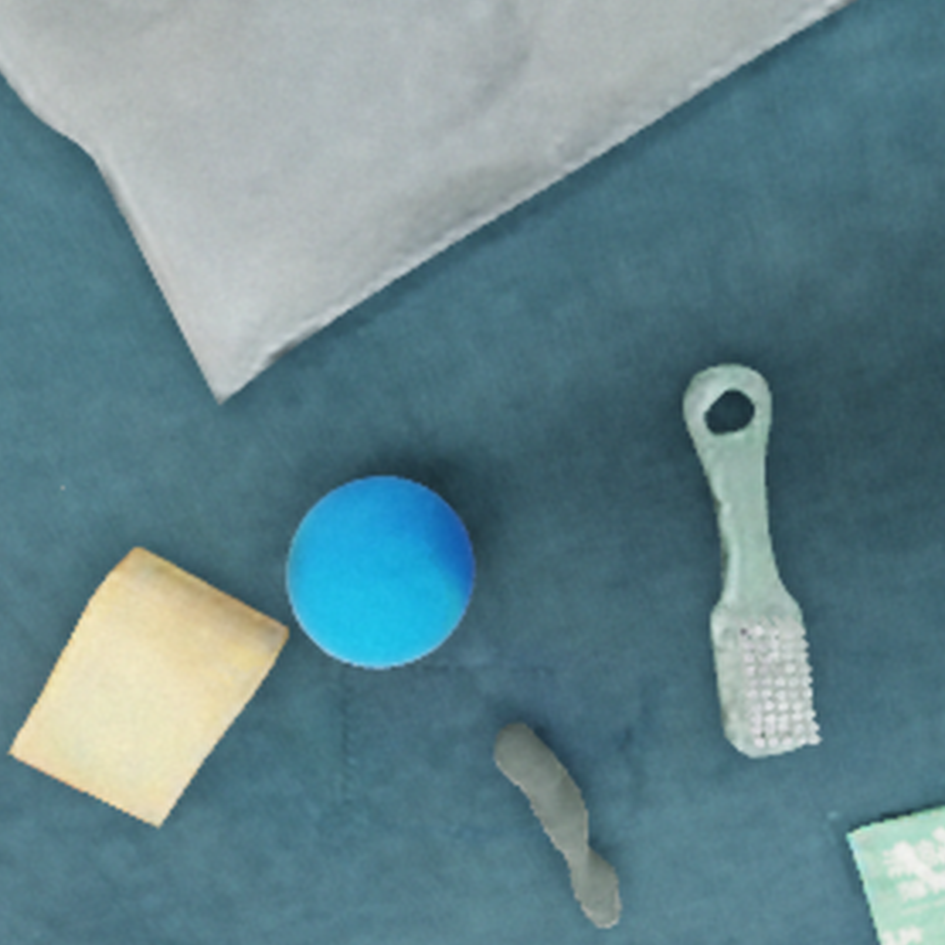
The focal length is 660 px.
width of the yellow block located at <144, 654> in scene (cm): 7
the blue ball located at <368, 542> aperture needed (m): 0.06
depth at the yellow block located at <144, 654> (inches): 10
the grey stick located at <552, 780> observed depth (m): 0.27
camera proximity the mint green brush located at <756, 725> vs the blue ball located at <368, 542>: blue ball
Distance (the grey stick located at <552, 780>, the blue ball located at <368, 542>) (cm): 14
